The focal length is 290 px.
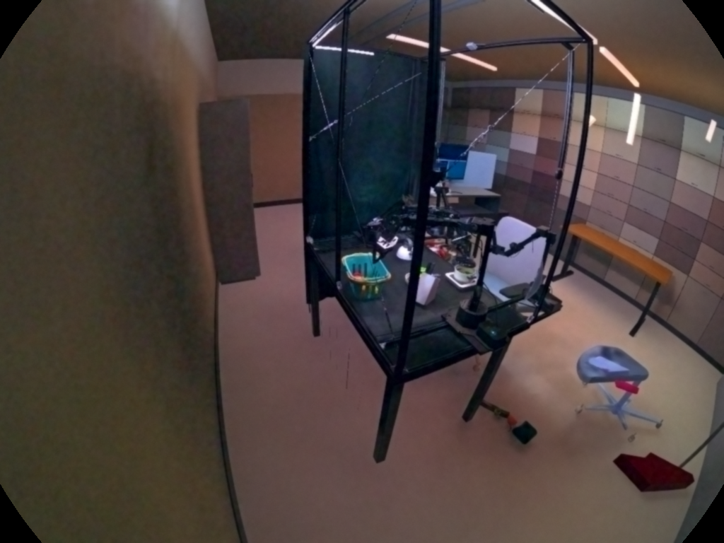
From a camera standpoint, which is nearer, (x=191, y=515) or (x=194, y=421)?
(x=191, y=515)

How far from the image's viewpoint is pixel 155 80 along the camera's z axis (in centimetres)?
80.0

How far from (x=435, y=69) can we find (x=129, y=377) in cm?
102.1

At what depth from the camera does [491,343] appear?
101.2 cm

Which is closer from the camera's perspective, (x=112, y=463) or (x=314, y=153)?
(x=112, y=463)

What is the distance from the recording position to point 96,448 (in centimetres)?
28.1

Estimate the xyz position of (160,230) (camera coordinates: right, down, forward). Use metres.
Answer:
(-0.825, -0.169, 0.975)

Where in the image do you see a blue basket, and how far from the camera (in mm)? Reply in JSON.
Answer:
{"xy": [381, 268], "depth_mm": 1371}

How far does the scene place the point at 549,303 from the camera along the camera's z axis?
1245 millimetres

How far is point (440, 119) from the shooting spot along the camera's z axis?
66.19 inches

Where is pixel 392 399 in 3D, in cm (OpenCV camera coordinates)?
(11.3, 47.8, 100.9)

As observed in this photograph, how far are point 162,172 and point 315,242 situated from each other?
1.070m

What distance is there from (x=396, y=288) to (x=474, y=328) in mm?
460

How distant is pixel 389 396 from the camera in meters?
1.012

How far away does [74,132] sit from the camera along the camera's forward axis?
0.324 metres

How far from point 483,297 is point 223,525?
1576 millimetres

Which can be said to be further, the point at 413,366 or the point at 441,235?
the point at 441,235

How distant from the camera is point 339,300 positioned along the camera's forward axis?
1.342m
